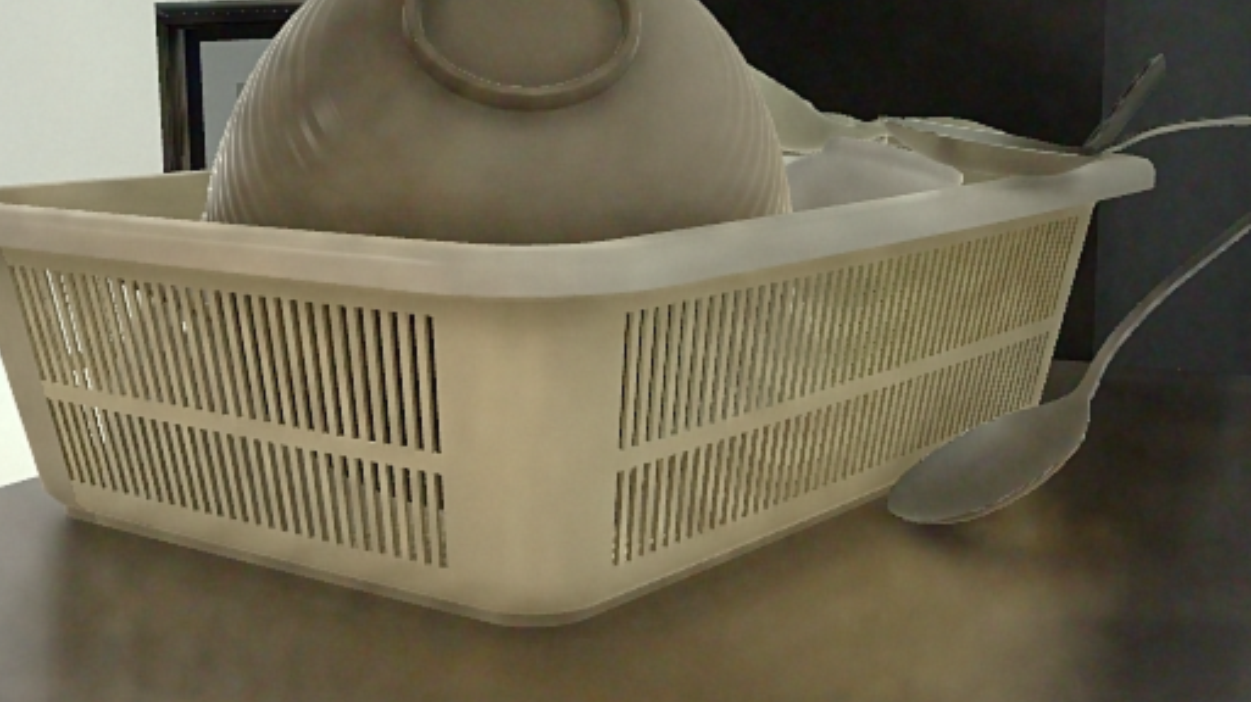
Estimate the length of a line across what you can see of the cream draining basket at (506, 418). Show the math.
True size ≈ 35.2 cm
Edges: (15, 403), (1043, 386)
Size in the image = √((1043 − 15)² + (403 − 386)²) = 1028 px
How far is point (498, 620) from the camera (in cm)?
47.1
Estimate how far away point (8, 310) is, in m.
0.56
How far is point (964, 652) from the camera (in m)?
0.45
